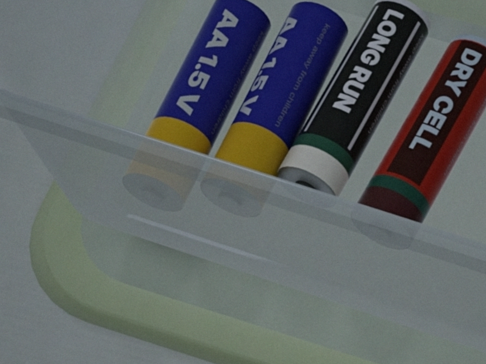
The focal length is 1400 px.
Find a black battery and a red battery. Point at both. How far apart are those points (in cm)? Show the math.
Black battery: at (351, 99), depth ≈ 29.7 cm
Red battery: at (399, 189), depth ≈ 28.6 cm
Gap across the image ≈ 2.1 cm
Depth gap = 29.7 − 28.6 = 1.1 cm
Total distance = √(gap across the image² + depth gap²) = √(2.1² + 1.1²) = 2.4 cm
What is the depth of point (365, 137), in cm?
29.7
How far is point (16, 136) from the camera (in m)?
0.314
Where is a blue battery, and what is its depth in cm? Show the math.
Location: (195, 101)
Opposite edges: (183, 61), (240, 89)
Apparent size = √((240 − 183)² + (89 − 61)²) = 64 px
Real size ≈ 1.4 cm
Distance = focal length × real size / apparent size = 1400 × 1.4 / 64 = 30.6 cm
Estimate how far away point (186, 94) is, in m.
0.297
